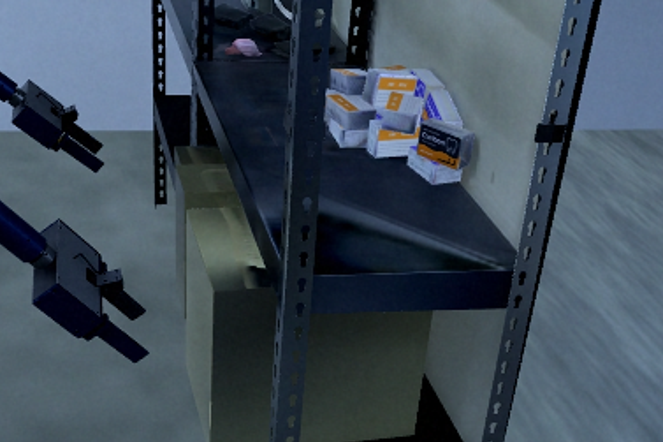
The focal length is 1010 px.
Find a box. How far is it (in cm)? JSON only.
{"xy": [382, 88], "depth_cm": 170.8}
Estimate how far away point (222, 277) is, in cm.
148.0
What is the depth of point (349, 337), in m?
1.567
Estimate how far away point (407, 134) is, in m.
1.710
